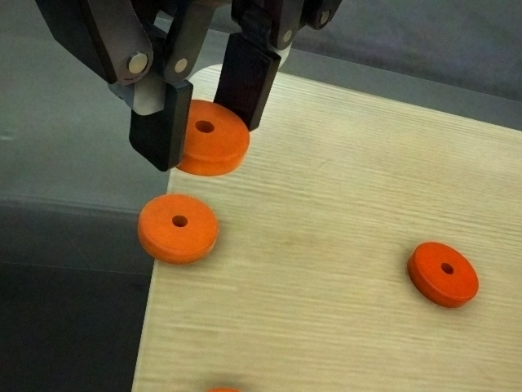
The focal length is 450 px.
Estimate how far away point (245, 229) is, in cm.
23.1
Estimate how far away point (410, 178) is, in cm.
30.5
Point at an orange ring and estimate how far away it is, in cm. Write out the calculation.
Location: (173, 222)
Edges: (138, 229), (218, 229)
Apparent size = 218 - 138 = 80 px
True size ≈ 3.7 cm
Distance = focal length * true size / apparent size = 450 * 3.7 / 80 = 20.8 cm
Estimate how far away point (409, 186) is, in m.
0.298
